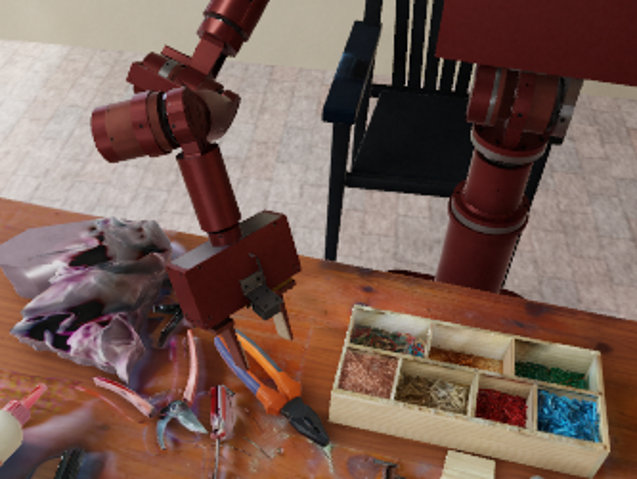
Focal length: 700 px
Question: Can you tell how far the wooden compartment box located at (x=351, y=412) is from the camera?
Answer: 83.0 cm

Question: What is the depth value of the spot at pixel (x=463, y=273)?
Answer: 131.8 cm

Question: how far is the wooden compartment box located at (x=351, y=412) from the chair located at (x=419, y=142) in real life
Answer: 120.7 cm

Question: Straight-line distance, the spot at pixel (x=463, y=273) to the spot at pixel (x=578, y=77)?
Answer: 44.0 cm

Question: What's the distance to the spot at pixel (x=555, y=378) from the camera position?
Answer: 88.9 cm

